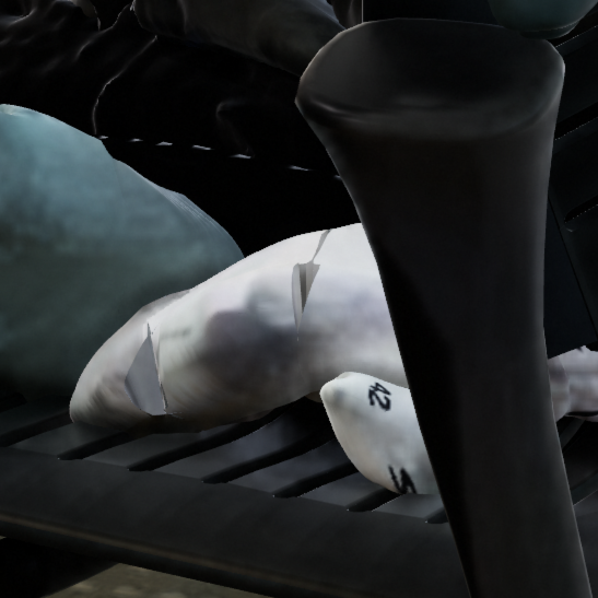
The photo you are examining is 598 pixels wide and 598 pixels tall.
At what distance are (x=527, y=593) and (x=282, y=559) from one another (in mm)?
99

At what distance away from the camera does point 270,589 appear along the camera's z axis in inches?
34.74

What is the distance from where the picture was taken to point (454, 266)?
0.774 meters

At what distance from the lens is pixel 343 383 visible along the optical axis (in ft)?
3.074

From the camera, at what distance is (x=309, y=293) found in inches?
37.09

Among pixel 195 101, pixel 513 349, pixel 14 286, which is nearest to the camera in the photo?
pixel 513 349

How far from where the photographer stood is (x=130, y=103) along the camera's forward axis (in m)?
1.092

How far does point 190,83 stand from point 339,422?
18.1 cm

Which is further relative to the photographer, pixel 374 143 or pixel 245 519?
pixel 245 519

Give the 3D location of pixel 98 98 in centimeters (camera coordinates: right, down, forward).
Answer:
(-7.1, -7.1, 109.6)

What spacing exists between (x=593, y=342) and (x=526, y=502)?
0.074m

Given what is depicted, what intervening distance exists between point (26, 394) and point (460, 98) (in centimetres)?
34.0

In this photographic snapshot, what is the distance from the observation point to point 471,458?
803mm

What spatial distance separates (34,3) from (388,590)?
1.229ft

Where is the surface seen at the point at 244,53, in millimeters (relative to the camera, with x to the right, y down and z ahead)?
(-18, -83, 1037)

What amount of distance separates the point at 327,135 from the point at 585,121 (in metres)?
0.233

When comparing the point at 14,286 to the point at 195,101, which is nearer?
the point at 14,286

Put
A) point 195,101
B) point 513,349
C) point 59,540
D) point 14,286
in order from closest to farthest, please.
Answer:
1. point 513,349
2. point 59,540
3. point 14,286
4. point 195,101

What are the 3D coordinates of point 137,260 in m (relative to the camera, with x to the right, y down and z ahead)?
(-0.051, -0.012, 0.975)

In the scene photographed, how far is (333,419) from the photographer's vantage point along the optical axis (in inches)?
37.06

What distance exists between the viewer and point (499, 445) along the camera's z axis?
80.0 cm

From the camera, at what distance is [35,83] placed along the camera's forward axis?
3.700 feet

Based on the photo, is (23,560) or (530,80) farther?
(23,560)
